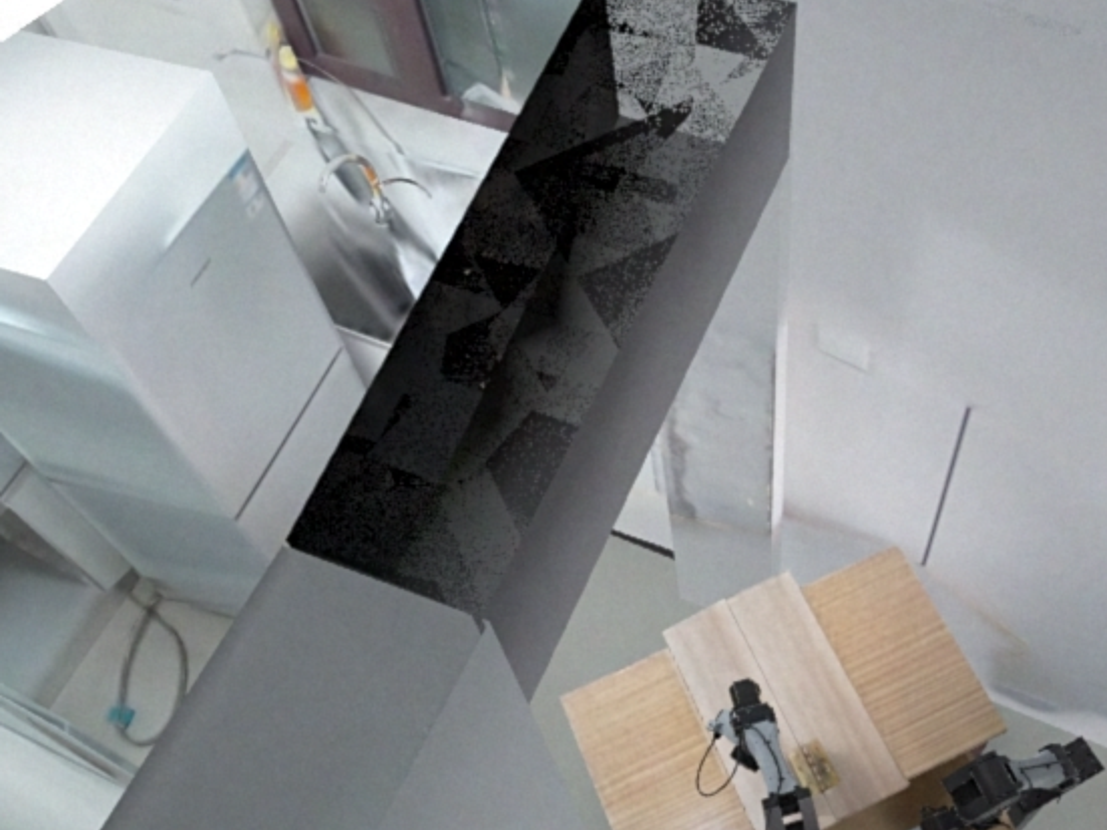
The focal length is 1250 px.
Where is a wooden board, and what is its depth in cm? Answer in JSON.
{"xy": [832, 698], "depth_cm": 278.8}
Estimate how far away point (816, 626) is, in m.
2.88
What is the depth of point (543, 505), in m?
1.29
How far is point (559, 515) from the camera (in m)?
1.36
